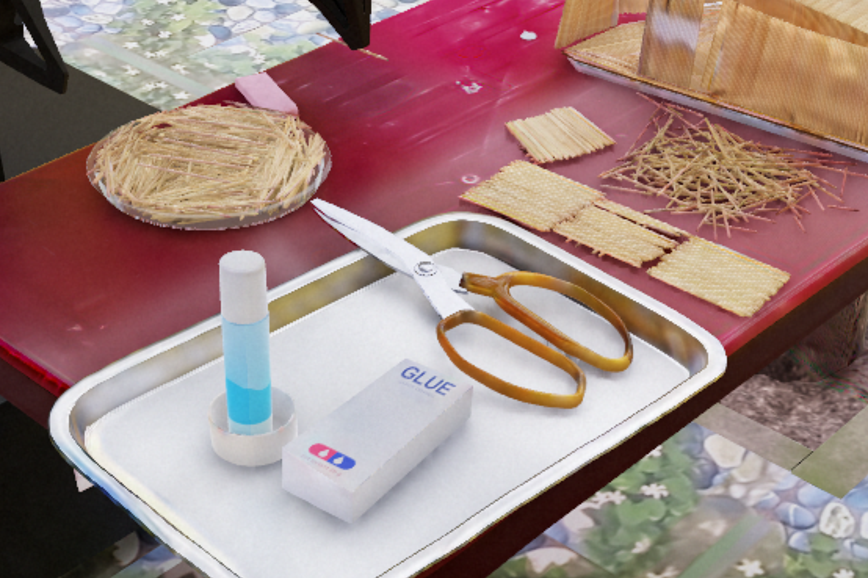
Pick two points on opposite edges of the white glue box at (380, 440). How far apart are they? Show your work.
Actual size ≈ 4.7 cm
Edges: (346, 402), (408, 471)
Apparent size = √((408 − 346)² + (471 − 402)²) = 93 px
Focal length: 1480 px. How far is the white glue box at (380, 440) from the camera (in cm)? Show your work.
Depth = focal length × actual size / apparent size = 1480 × 4.7 / 93 = 74.8 cm
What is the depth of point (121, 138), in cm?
96.4
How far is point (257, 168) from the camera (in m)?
0.93
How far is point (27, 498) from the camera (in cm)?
126.9
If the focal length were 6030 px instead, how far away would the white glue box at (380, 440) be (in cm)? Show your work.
Depth = focal length × actual size / apparent size = 6030 × 4.7 / 93 = 304.7 cm
